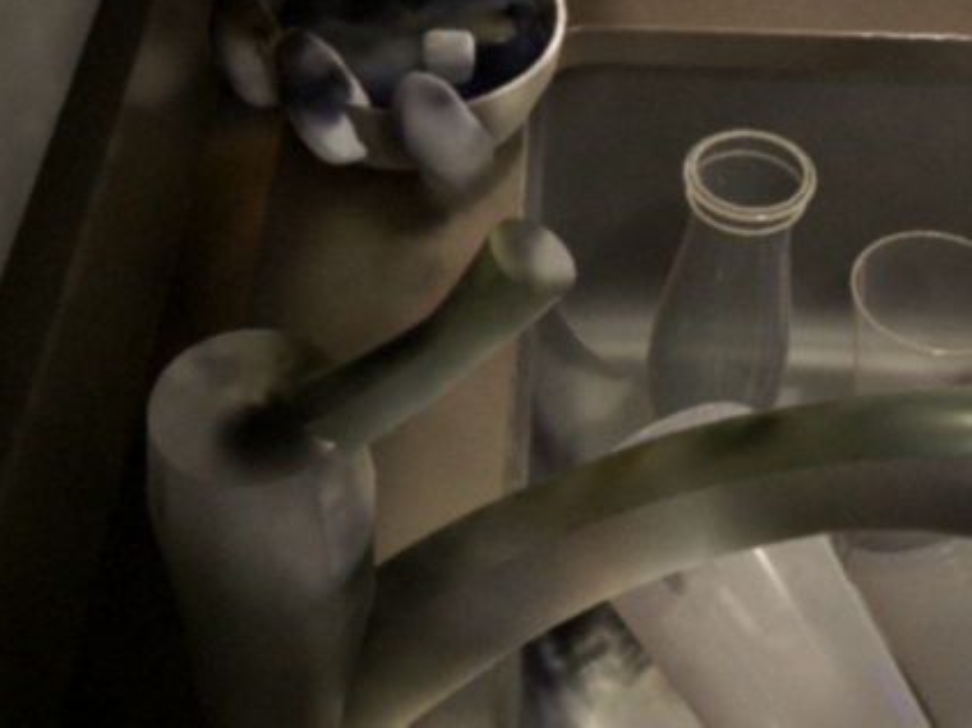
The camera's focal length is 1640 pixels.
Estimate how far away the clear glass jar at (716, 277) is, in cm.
72.4
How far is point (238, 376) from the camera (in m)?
0.351
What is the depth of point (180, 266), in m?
0.634
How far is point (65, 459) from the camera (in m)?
0.496
